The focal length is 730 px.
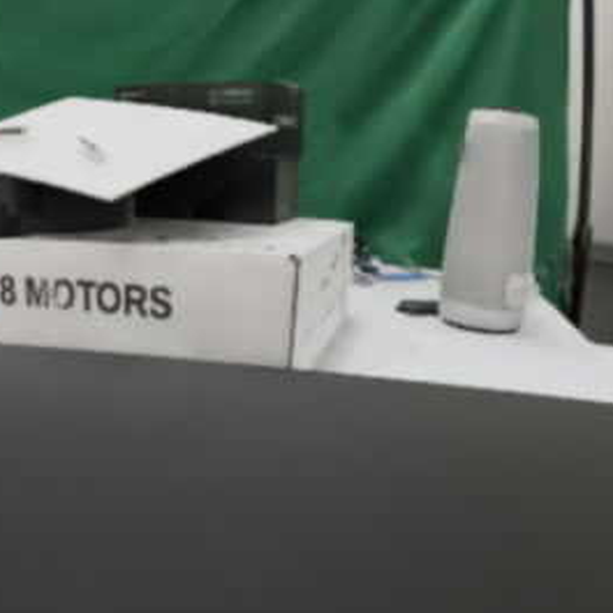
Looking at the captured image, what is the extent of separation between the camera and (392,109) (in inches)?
53.17

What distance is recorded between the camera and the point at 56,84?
1.416 metres

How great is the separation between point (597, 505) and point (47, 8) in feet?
4.733

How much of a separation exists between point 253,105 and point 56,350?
332 millimetres

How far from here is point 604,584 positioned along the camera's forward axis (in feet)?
0.927

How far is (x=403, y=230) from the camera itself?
138.8cm

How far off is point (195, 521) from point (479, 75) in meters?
1.193

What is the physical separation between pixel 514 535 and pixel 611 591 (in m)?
0.058

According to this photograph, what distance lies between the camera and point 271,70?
136.3 centimetres

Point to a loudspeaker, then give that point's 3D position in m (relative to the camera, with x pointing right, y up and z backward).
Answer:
[505,202], at (0.227, 0.123, -0.818)

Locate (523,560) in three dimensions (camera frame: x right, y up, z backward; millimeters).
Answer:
(98, -110, -300)

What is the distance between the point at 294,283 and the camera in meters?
0.554

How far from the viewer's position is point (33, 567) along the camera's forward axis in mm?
266

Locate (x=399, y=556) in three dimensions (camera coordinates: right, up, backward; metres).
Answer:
(0.041, -0.106, -0.299)

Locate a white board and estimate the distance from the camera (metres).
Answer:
[100,146], 0.634 metres

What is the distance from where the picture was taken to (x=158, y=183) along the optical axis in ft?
2.562
